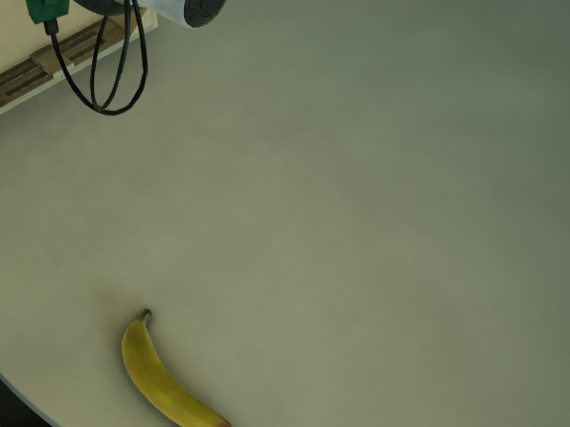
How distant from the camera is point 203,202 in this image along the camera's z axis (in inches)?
79.39

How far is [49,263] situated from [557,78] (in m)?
0.69

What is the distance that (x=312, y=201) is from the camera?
2.04 metres

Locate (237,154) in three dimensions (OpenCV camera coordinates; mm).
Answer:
(-57, -71, 2056)

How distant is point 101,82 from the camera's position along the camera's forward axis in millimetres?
2084

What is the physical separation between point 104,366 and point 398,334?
33.9cm

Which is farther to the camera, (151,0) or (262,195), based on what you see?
(262,195)

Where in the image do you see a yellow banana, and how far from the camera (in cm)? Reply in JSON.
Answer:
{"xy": [166, 390], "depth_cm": 184.8}

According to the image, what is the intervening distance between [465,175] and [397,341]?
248 millimetres

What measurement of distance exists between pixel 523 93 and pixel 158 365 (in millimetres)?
616

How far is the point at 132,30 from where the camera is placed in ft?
6.78

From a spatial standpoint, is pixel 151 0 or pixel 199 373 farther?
pixel 199 373

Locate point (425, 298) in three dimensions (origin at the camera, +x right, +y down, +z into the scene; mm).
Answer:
(163, 99, 1988)

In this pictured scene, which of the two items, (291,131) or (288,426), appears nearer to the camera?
(288,426)

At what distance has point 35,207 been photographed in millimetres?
1985

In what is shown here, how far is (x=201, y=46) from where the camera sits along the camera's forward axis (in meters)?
2.13

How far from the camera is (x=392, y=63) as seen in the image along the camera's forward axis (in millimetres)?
2152

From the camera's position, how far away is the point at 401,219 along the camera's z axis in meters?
2.04
